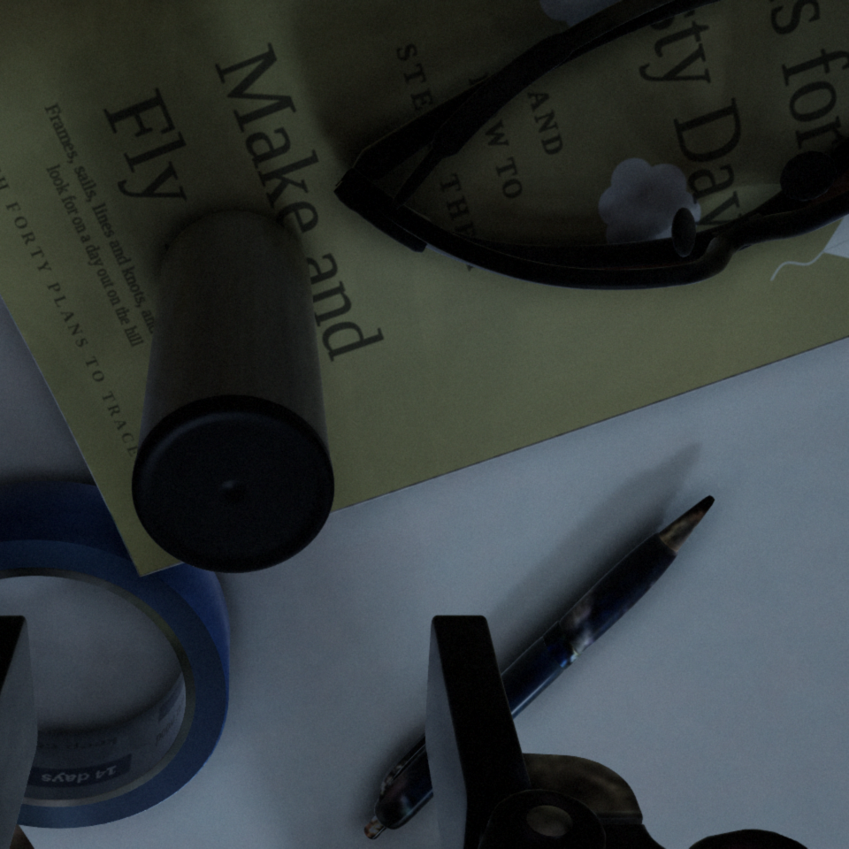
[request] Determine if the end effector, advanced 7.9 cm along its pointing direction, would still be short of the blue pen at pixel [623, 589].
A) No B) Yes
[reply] B)
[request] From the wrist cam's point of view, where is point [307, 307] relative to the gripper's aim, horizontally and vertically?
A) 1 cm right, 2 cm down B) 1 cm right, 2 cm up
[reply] B)
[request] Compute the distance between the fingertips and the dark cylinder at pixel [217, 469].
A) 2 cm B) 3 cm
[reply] B)
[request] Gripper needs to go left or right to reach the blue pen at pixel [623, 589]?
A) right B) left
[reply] A)
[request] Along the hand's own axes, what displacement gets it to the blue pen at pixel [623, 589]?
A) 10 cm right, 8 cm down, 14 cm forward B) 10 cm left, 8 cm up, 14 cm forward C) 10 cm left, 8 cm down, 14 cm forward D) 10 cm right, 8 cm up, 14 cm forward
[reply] A)
